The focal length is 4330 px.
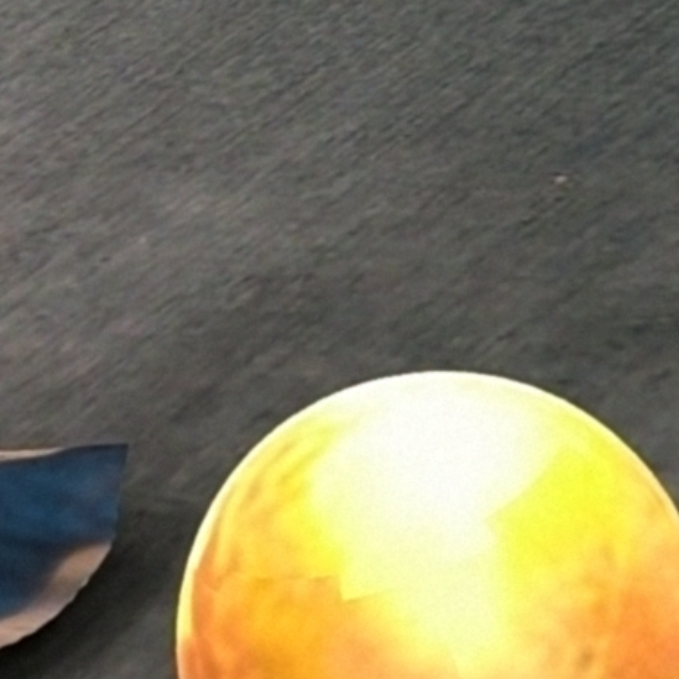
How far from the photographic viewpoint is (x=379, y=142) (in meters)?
0.771

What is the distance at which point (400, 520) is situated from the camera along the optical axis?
1.626 feet

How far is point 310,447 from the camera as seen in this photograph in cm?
50.8

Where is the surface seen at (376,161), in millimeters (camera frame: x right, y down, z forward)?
(7, -31, 763)

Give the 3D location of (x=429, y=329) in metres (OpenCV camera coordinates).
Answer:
(0.014, -0.002, 0.690)

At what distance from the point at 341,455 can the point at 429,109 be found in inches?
11.02

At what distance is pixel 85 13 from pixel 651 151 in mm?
200

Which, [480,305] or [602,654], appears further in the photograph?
[480,305]

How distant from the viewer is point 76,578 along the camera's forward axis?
63.2cm

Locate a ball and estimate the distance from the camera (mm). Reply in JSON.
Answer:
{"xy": [483, 539], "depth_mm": 494}

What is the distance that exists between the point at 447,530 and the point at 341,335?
0.206 meters

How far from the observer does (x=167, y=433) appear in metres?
0.687

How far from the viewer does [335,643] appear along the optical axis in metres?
0.494

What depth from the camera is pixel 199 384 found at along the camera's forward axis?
0.701 metres

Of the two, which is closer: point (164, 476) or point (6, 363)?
point (164, 476)

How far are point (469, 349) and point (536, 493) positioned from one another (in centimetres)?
18.0

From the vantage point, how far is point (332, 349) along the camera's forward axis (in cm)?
69.6
